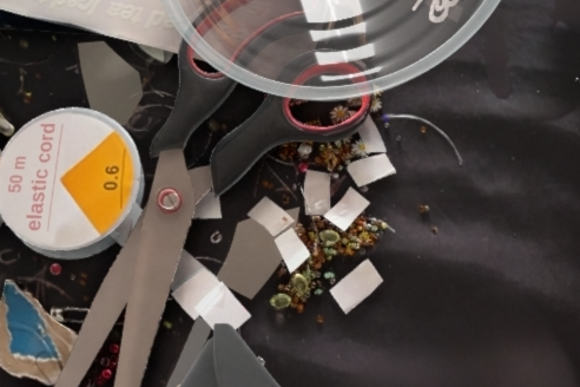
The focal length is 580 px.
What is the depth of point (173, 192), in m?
0.234
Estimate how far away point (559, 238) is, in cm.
23.3
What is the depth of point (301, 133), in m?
0.244
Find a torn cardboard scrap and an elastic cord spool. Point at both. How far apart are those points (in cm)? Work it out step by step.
Torn cardboard scrap: pixel (43, 339), depth ≈ 21.9 cm
Elastic cord spool: pixel (94, 163), depth ≈ 23.9 cm
Difference in the image plane ≈ 7.4 cm
Depth difference = 23.9 − 21.9 = 2.0 cm
Total distance = √(difference in the image plane² + depth difference²) = √(7.4² + 2.0²) = 7.7 cm
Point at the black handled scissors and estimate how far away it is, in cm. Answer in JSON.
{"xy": [166, 215], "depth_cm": 23.2}
